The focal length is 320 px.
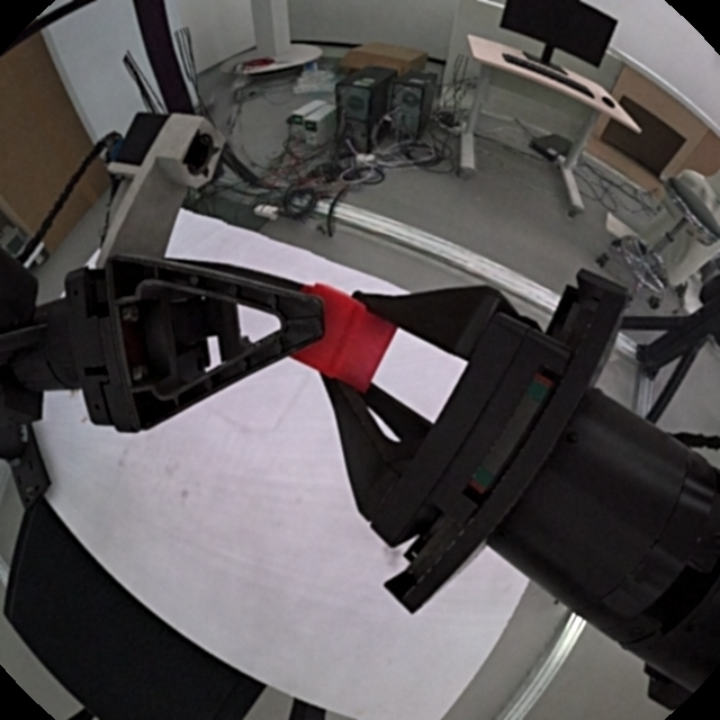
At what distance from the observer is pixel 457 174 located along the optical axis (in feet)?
4.391

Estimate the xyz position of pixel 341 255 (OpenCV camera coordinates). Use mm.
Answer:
(-67, -377, 1135)

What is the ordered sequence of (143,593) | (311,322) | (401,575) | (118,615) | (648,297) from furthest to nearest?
(648,297), (118,615), (143,593), (311,322), (401,575)

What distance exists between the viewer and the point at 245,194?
119.5 cm

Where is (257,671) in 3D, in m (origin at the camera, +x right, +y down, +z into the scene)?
(-0.113, 0.341, 0.227)

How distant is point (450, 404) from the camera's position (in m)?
0.074

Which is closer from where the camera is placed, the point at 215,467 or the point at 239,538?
the point at 239,538

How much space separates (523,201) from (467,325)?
5.447 ft

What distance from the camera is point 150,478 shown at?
0.301 m

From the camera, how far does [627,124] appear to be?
0.772 meters

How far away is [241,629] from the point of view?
24.7 cm

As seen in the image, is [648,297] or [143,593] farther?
[648,297]

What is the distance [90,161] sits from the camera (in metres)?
0.138

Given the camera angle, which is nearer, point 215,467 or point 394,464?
point 394,464

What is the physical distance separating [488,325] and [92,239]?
1.872 m

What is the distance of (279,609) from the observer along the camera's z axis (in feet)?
0.854

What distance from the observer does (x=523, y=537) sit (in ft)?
0.202

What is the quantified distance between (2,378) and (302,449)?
0.279m

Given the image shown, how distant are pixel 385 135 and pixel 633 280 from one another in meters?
1.504

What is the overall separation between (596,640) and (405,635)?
3.798 ft

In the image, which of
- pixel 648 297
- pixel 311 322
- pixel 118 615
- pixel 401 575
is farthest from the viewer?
pixel 648 297

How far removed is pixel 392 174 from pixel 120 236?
1480 mm

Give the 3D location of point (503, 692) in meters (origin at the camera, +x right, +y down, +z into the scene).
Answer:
(0.472, 1.095, 0.586)
